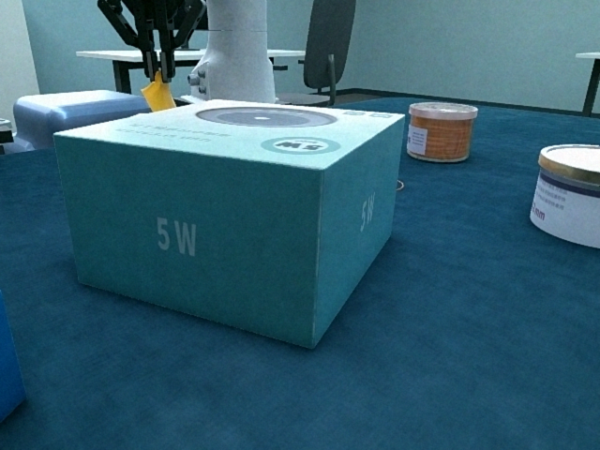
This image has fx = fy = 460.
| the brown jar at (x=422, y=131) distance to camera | 23 inches |
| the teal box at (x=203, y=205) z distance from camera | 9 inches |
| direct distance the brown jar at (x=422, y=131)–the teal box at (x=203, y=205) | 16 inches |
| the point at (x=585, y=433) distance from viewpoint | 7 inches |
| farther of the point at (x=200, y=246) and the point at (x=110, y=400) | the point at (x=200, y=246) |
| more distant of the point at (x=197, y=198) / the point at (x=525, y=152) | the point at (x=525, y=152) |
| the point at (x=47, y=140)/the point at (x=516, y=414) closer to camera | the point at (x=516, y=414) |
